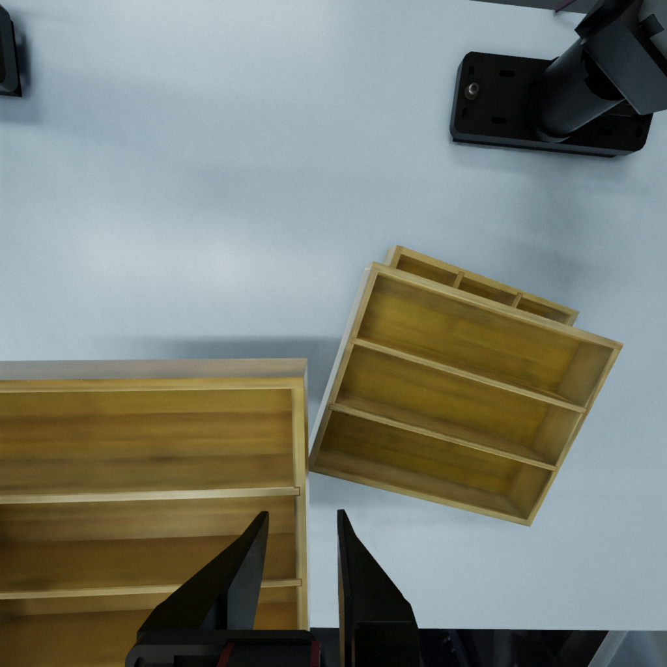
[request] What depth would a depth sensor at the camera report for the wooden utensil box @ [434, 356]?
a: 6.5 inches
b: 11.2 inches
c: 19.5 inches
d: 3.7 inches
[reply] b: 11.2 inches
[request] Depth order question: does pixel [568, 316] come after pixel [243, 410] going away from the camera?
a: No
b: Yes
[reply] b: Yes
[request] Check whether pixel [389, 360] lies at a greater depth than pixel [53, 452].
a: No
b: Yes
[reply] b: Yes
[request] What distance separates pixel [557, 7] from the camera?
a: 3.2 inches
b: 5.8 inches
c: 10.4 inches
[reply] c: 10.4 inches
[request] Guess how far pixel [14, 603] is from the lens.
a: 13.7 inches
b: 4.9 inches
c: 22.9 inches
d: 8.2 inches
[reply] d: 8.2 inches
